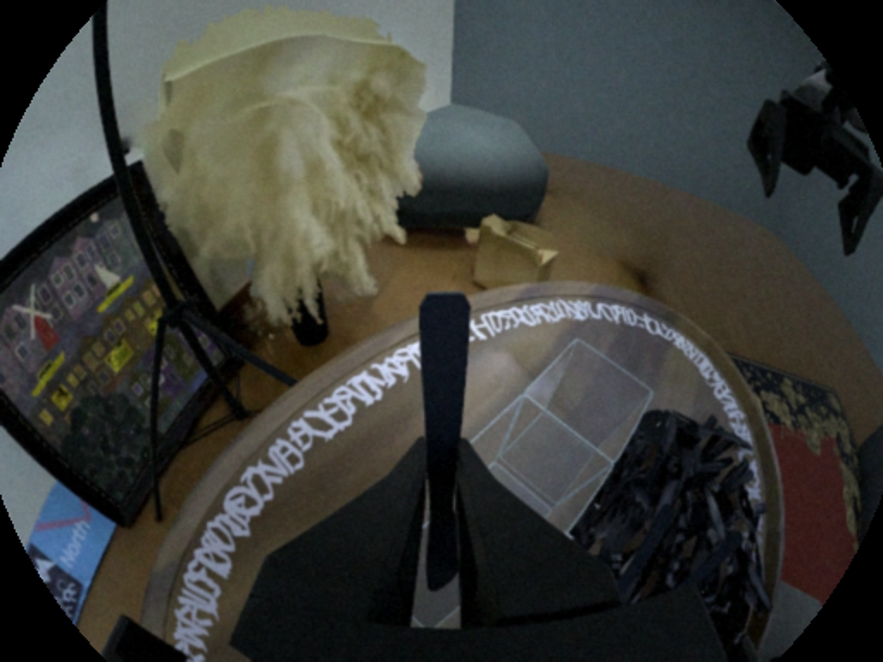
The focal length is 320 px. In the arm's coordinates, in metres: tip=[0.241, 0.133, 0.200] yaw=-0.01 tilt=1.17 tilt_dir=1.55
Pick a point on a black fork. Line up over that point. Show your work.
Black fork: at (642, 493)
Going straight down, the gripper lands at: (436, 530)
Offset right in the picture ≈ 0.175 m
Offset up in the picture ≈ 0.014 m
Picture right, in the arm's axes = (cos(yaw), sin(yaw)) = (cos(-0.01), sin(-0.01)) = (1.000, -0.010)
Picture up, in the arm's axes = (-sin(yaw), cos(yaw)) = (0.010, 1.000)
Move = offset right × picture right + offset up × picture up = 0.175 × (1.000, -0.010) + 0.014 × (0.010, 1.000) = (0.175, 0.012) m
New position = tip + move = (0.241, 0.133) + (0.175, 0.012) = (0.416, 0.145) m
Distance to move = √(0.175² + 0.012²) = 0.175 m
Lined up to begin with (within 0.02 m)? 0.175 ≥ 0.02, so no
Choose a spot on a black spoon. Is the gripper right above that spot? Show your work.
Black spoon: at (745, 514)
Going straight down, the gripper lands at: (436, 530)
Offset right in the picture ≈ 0.322 m
Offset up in the picture ≈ -0.036 m, after correcting for the viewing angle (in raw pixels, the point is above the landing spot)
Picture right, in the arm's axes = (cos(yaw), sin(yaw)) = (cos(-0.01), sin(-0.01)) = (1.000, -0.010)
Picture up, in the arm's axes = (-sin(yaw), cos(yaw)) = (0.010, 1.000)
Move = offset right × picture right + offset up × picture up = 0.322 × (1.000, -0.010) + (-0.036) × (0.010, 1.000) = (0.322, -0.039) m
New position = tip + move = (0.241, 0.133) + (0.322, -0.039) = (0.563, 0.094) m
Distance to move = √(0.322² + (-0.039)²) = 0.324 m
Lined up (within 0.02 m)? 0.324 ≥ 0.02, so no
